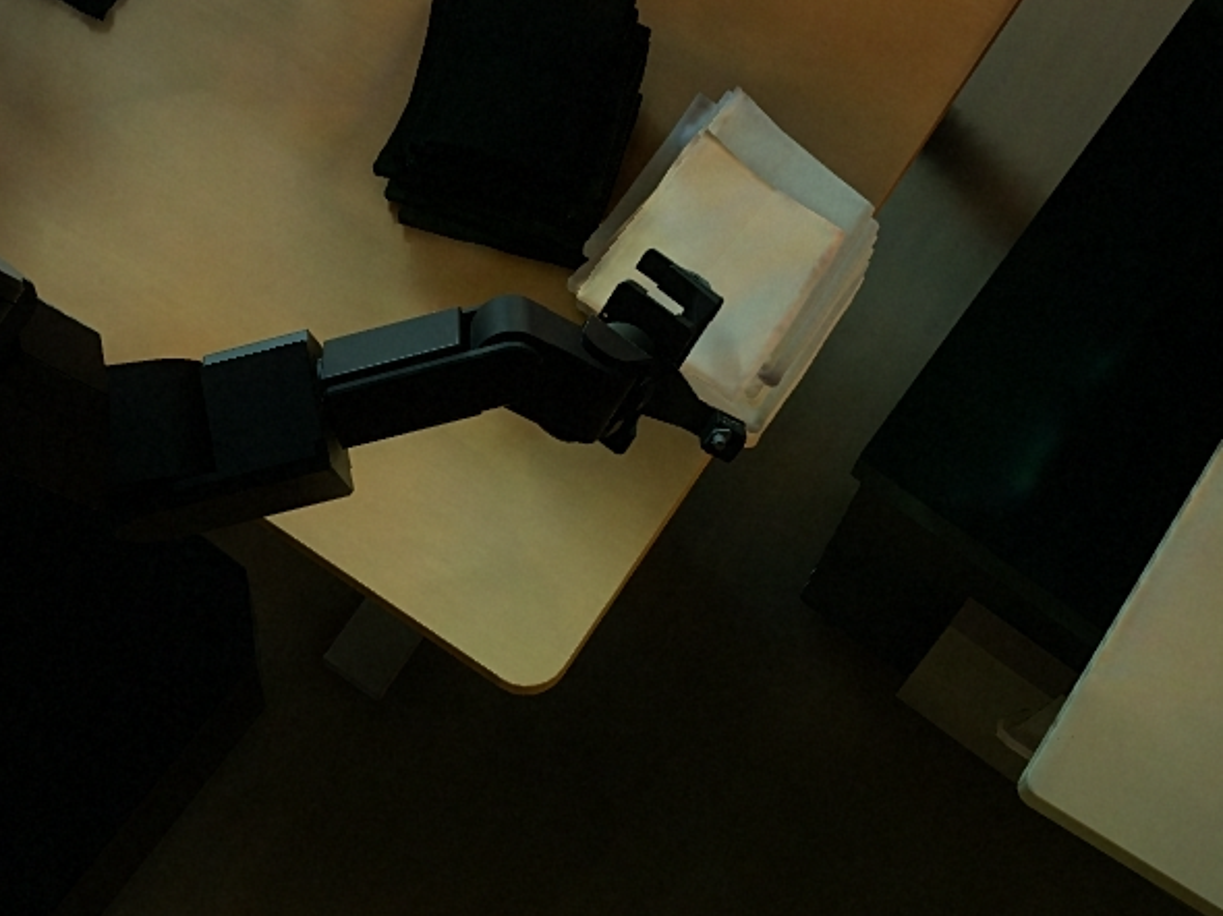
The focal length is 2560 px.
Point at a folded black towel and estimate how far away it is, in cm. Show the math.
Position in the image: (488, 86)
Endpoints: (445, 45), (605, 98)
Size in the image = √((605 - 445)² + (98 - 45)²) = 169 px
True size ≈ 13.9 cm
Depth = focal length × true size / size in the image = 2560 × 13.9 / 169 = 210.6 cm
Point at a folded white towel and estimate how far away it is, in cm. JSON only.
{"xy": [850, 260], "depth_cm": 196.1}
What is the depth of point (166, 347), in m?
2.006
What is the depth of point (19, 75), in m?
2.105
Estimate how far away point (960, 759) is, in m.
2.611
